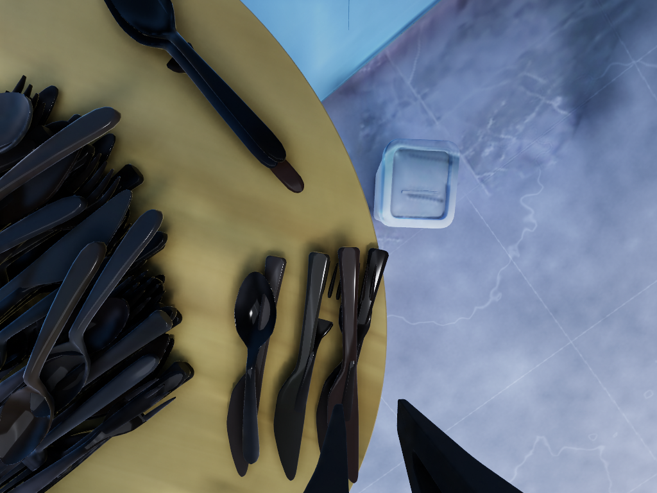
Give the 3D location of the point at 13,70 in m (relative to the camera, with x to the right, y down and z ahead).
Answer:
(-0.193, -0.108, 0.123)

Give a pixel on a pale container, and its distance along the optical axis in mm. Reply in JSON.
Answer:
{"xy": [411, 193], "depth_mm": 602}

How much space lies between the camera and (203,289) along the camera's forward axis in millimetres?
137

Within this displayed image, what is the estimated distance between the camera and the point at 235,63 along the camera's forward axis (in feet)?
0.407

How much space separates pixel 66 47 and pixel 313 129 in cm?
15.7

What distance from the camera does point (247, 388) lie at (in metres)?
0.128

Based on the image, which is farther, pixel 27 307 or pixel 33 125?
pixel 27 307

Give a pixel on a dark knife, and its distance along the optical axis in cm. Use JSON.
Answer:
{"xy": [346, 269], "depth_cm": 12.4}

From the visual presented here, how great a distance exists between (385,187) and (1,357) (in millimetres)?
640

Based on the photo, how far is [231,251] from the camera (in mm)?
134

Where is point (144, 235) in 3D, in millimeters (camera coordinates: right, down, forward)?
(-101, -6, 110)

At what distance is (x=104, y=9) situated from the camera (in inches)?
4.76

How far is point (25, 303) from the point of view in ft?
0.442

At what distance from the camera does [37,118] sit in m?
0.113

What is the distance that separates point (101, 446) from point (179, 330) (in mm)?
107

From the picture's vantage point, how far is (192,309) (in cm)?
13.8

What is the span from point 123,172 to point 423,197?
2.104ft

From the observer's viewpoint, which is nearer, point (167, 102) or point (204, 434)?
point (167, 102)
